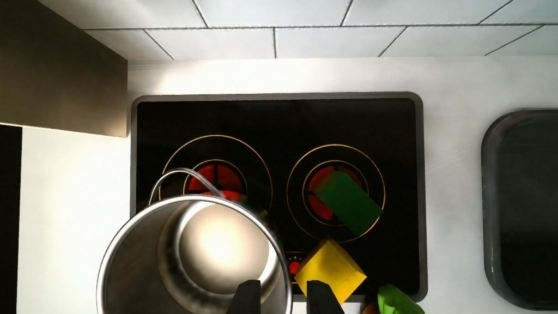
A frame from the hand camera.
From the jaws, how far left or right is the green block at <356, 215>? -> 51 mm to the right to line up with the green block at <356, 215>.
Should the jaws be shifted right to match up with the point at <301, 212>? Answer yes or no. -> yes
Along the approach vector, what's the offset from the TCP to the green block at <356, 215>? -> About 20 mm.
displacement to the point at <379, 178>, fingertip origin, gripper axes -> Should be 90 mm to the right, 56 mm up and 59 mm forward.
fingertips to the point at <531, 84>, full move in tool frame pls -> You'd move 233 mm to the right, 142 mm up and 76 mm forward.
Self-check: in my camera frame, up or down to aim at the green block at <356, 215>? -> Up from the camera's view.
